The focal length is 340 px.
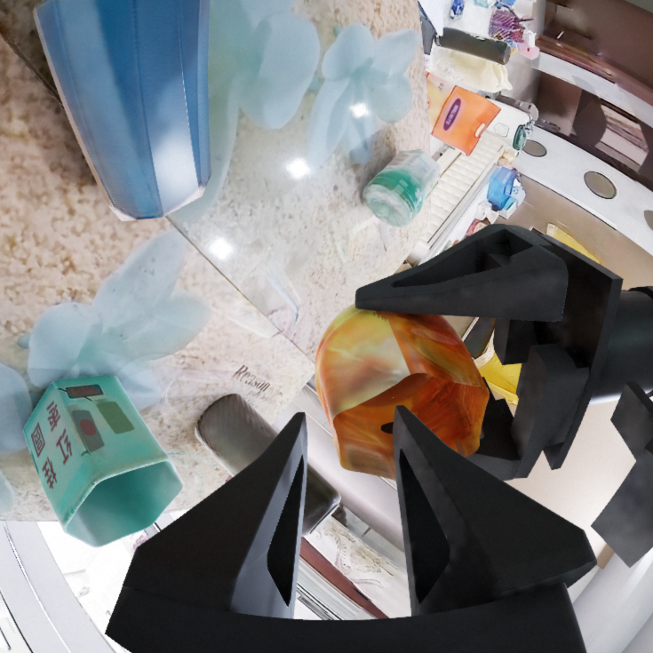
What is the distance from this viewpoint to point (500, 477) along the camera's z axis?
0.139 m

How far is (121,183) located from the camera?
0.123 meters

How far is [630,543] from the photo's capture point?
0.059 metres

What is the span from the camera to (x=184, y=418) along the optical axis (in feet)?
1.122

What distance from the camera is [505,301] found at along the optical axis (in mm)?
101

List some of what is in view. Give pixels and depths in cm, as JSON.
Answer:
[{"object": "blue cup", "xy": [121, 77], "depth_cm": 8.3}, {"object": "teal hexagonal tub", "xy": [95, 429], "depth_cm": 17.8}, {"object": "green white cup", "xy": [394, 190], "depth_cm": 32.6}]

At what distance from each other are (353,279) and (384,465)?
35.9 cm

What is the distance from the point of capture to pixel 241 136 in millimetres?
209

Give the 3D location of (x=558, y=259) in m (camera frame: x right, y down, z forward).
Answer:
(0.075, -0.022, 0.090)

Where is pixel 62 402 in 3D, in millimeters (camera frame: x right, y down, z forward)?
(-182, 52, 178)

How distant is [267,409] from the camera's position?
0.492m

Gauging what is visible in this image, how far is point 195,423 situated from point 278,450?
325mm

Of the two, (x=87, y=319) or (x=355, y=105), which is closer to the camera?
(x=87, y=319)

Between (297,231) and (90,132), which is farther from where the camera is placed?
(297,231)

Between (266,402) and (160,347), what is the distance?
0.236m

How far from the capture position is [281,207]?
0.284 m

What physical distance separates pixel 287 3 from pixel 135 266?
21.6cm

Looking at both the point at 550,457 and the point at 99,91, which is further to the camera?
the point at 550,457
